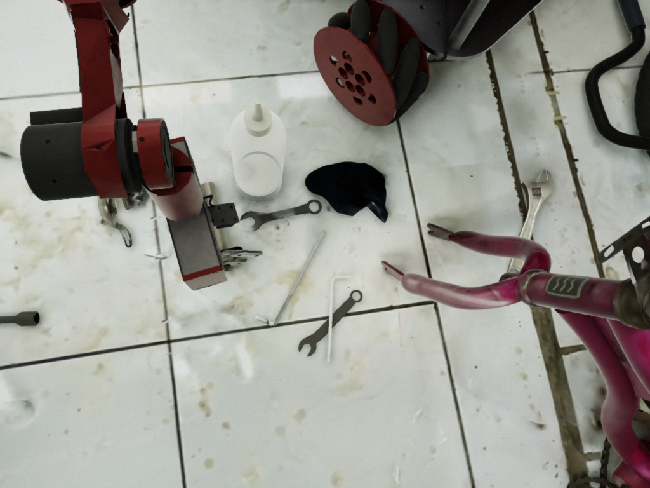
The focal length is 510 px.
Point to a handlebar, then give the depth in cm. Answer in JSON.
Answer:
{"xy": [635, 24], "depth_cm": 93.8}

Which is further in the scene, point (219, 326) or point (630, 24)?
point (630, 24)

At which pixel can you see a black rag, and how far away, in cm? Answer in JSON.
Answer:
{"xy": [336, 182], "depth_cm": 80.9}

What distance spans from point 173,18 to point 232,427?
66.4 centimetres

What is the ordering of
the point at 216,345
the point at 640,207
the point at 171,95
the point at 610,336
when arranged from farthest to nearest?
the point at 640,207
the point at 171,95
the point at 216,345
the point at 610,336

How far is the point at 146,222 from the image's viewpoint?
782mm

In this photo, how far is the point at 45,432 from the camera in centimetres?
70.1

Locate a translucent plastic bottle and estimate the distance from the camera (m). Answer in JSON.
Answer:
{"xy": [250, 175], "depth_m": 0.694}

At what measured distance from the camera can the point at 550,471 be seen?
77.1cm

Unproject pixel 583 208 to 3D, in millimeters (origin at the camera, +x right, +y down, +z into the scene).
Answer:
(441, -60, 877)

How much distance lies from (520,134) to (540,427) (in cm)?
48.4

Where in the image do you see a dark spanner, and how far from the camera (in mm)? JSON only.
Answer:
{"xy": [319, 332], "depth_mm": 771}

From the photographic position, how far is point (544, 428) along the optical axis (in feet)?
2.575

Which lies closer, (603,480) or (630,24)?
(603,480)

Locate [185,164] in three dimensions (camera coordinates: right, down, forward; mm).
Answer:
(-125, -71, 462)

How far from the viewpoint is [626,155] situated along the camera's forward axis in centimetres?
91.1

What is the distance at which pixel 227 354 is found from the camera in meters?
0.753

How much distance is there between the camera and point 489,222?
2.792 ft

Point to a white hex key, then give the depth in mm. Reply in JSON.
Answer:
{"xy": [332, 305], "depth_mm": 780}

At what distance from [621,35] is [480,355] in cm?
67.1

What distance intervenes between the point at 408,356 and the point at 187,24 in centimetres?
65.4

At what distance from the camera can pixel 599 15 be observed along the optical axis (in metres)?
0.973
